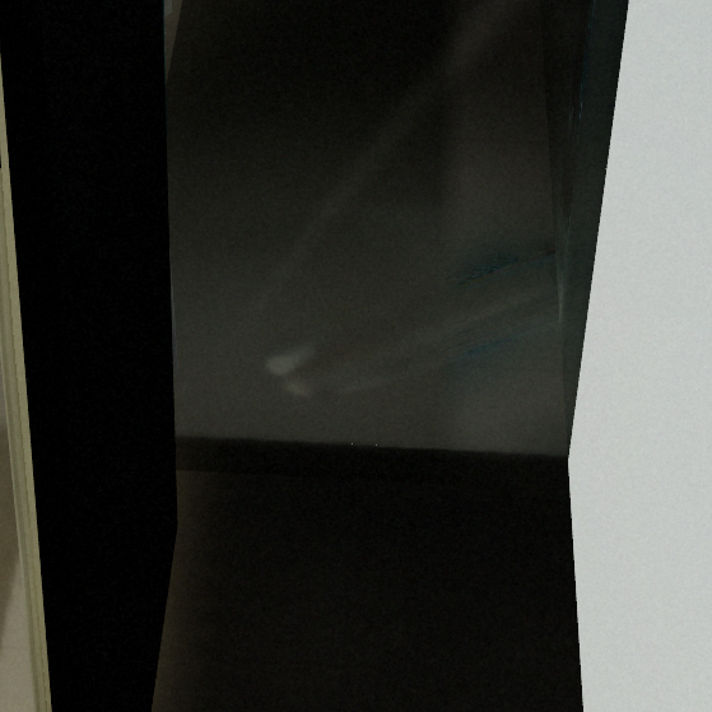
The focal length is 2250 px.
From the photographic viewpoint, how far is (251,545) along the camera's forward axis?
3852 millimetres

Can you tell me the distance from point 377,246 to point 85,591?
2022mm

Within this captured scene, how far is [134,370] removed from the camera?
10.138ft

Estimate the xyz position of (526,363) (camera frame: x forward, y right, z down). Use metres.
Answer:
(4.289, 0.325, 0.015)

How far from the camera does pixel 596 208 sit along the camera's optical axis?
3.810 meters

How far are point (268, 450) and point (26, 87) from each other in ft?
6.300

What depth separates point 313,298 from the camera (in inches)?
174.32

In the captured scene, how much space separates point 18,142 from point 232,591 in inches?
65.05

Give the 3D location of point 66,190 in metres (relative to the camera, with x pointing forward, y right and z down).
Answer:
(2.363, -0.303, -0.174)

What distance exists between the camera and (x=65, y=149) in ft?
7.685

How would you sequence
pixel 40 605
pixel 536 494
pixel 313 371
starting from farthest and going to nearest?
pixel 313 371 > pixel 536 494 > pixel 40 605

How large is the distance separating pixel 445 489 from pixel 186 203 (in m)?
1.019

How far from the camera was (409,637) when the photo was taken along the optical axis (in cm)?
369.1

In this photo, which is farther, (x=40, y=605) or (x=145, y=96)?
(x=145, y=96)

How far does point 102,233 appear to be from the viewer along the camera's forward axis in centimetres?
267.9

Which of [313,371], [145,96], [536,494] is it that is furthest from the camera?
[313,371]

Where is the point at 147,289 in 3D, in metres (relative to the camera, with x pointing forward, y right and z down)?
(3.217, -0.299, -0.095)

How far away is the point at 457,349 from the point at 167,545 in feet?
2.815

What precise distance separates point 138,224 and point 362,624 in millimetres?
947

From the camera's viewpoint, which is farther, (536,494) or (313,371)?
(313,371)

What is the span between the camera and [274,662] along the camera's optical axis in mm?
3632

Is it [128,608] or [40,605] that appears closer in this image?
[40,605]

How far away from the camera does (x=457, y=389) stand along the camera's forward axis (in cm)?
421.9
